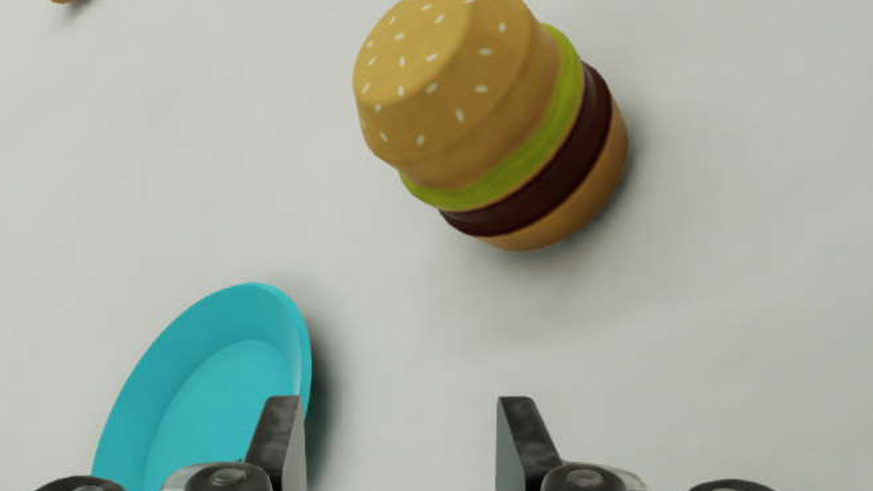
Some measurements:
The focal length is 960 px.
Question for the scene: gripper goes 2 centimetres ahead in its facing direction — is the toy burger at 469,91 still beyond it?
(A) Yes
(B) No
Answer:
(A)
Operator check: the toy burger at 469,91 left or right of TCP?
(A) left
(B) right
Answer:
(B)
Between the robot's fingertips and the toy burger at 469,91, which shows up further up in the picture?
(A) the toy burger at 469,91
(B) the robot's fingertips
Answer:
(A)
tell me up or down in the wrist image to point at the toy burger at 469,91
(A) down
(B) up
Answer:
(B)
